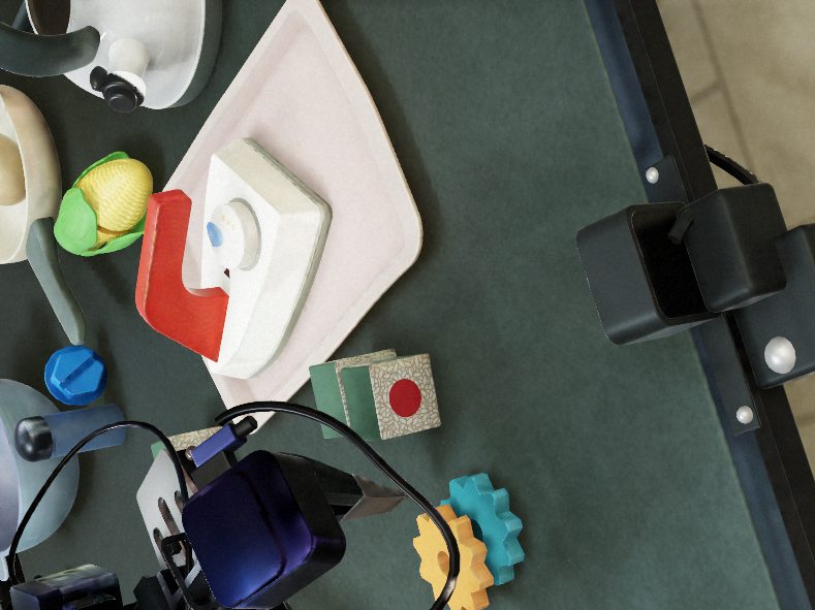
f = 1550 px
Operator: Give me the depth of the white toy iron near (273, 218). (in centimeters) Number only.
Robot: 76.2
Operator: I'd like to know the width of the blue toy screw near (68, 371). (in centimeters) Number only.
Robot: 3.8
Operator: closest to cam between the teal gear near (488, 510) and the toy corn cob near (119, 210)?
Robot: teal gear
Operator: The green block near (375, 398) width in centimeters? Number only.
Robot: 4.2
